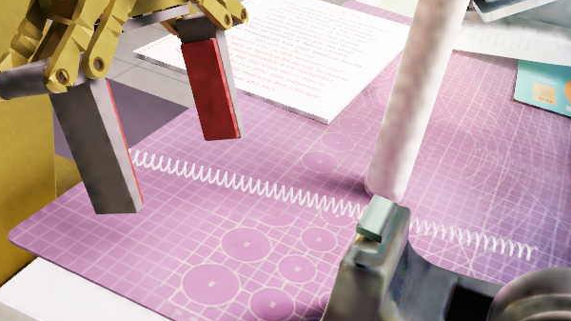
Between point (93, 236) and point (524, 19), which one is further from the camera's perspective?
point (524, 19)

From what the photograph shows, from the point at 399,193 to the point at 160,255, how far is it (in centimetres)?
17.8

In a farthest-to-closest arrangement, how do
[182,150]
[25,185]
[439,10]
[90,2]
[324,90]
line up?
[25,185] → [324,90] → [182,150] → [439,10] → [90,2]

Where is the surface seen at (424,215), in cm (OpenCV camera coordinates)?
(10.3, 4.1, 45.8)

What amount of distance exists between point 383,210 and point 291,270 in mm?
108

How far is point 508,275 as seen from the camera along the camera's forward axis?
415 millimetres

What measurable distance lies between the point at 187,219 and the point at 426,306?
0.585ft

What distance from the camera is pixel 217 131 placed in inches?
13.81

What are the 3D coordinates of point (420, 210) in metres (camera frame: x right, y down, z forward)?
(0.100, 0.037, 0.462)

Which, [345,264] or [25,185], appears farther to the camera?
[25,185]

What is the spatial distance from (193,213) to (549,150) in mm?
345

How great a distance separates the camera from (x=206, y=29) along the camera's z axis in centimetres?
33.3

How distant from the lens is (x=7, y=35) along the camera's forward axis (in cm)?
74.6

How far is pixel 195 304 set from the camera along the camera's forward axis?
35.6 cm

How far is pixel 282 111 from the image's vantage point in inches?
21.90

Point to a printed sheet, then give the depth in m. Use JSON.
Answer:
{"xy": [554, 45], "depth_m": 0.757}

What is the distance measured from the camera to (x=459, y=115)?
604mm

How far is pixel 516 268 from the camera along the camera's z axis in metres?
0.423
